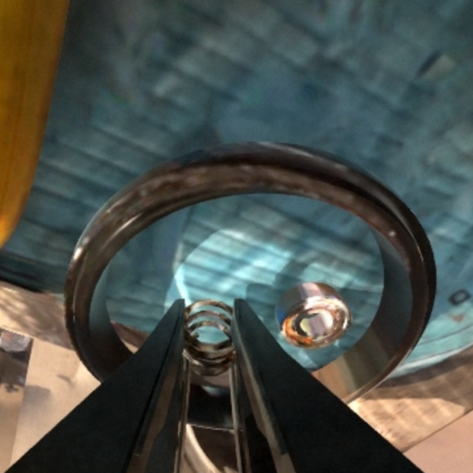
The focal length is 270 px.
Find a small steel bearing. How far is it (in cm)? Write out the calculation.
Pixel: (326, 304)
Opposite edges: (279, 326), (346, 303)
Size in the image = √((346 − 279)² + (326 − 303)²) = 71 px
Real size ≈ 3.1 cm
Depth = focal length × real size ÷ size in the image = 270 × 3.1 ÷ 71 = 11.8 cm
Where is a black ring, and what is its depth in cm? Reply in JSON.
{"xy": [199, 182], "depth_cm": 8.4}
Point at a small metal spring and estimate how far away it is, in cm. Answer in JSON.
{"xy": [193, 351], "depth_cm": 8.2}
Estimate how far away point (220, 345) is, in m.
0.08
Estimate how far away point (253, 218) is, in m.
0.11
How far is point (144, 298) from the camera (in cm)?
13.4
